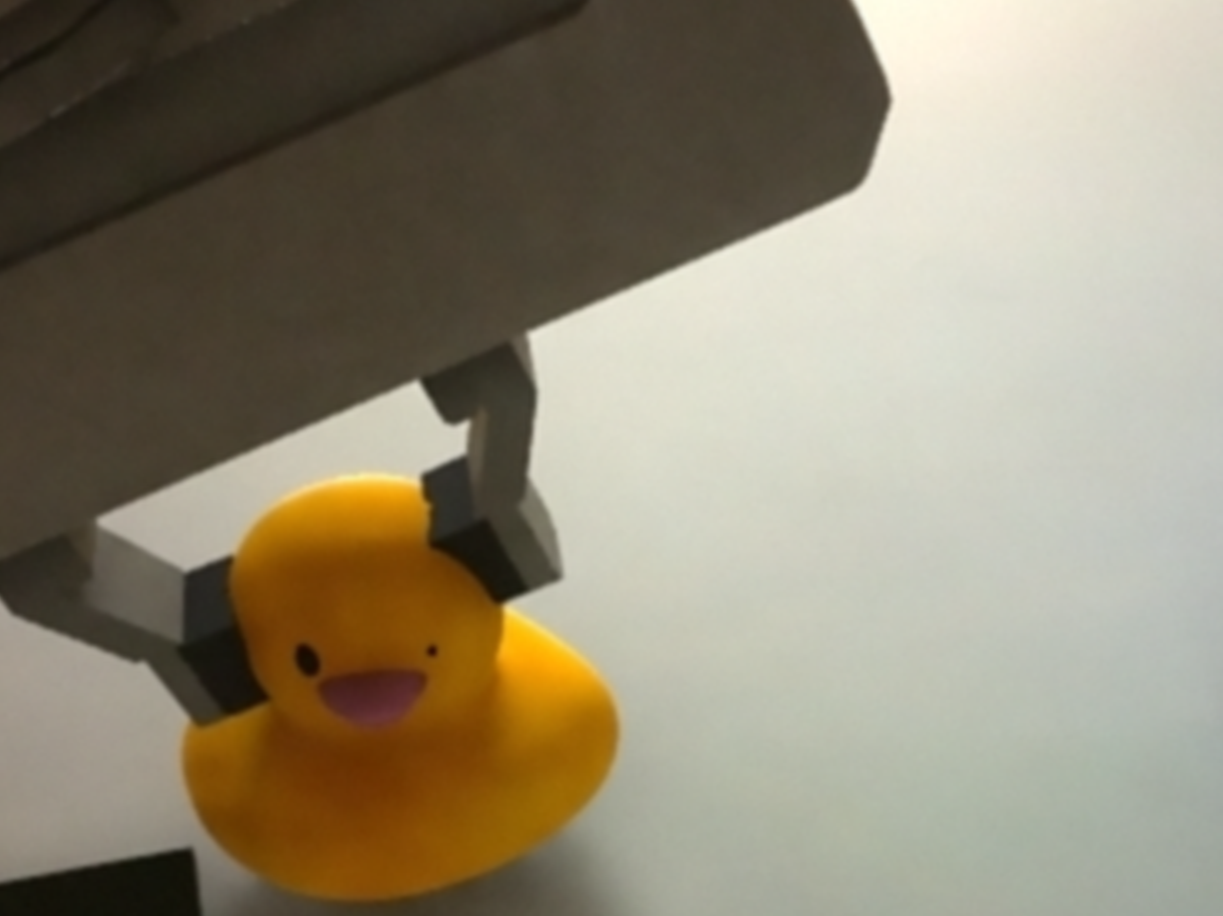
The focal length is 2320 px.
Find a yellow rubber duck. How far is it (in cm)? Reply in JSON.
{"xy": [338, 614], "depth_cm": 33.1}
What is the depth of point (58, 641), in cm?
45.6
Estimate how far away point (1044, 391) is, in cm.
51.9
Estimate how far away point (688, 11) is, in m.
0.280
